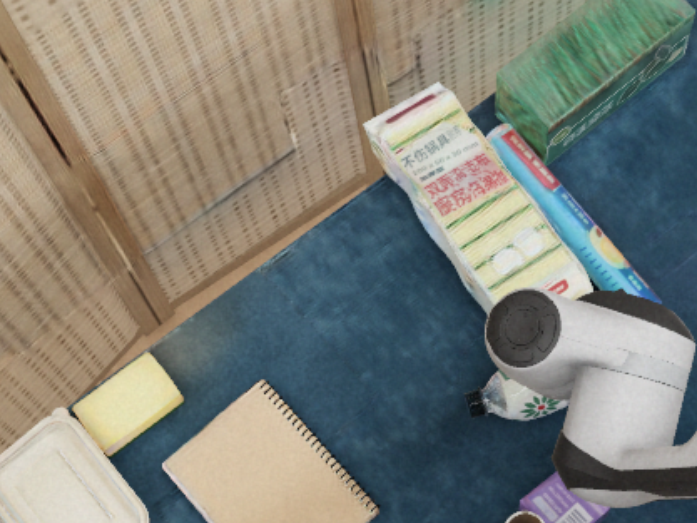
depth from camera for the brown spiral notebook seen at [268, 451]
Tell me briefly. Looks like 4.6 feet.
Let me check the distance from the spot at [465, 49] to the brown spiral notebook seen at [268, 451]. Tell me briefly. Roughly 3.3 feet in a straight line.
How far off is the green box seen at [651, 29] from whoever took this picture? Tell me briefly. The green box seen at [651, 29] sits about 4.9 feet away.
